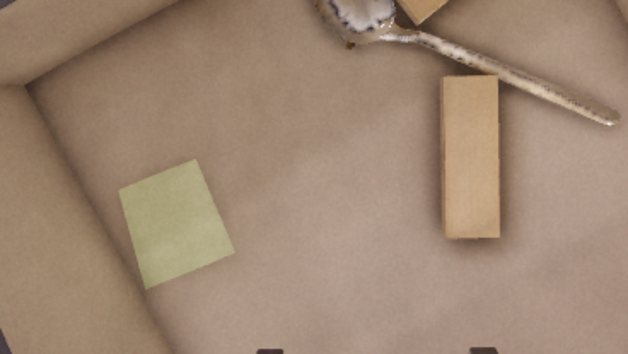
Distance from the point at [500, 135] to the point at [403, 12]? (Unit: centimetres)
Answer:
7.6
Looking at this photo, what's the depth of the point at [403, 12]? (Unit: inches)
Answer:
12.8
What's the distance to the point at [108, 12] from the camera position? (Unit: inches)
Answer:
12.0
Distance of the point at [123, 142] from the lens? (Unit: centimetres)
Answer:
33.8
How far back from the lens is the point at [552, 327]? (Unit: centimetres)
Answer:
33.3
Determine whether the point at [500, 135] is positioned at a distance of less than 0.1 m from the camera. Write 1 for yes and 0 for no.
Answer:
0
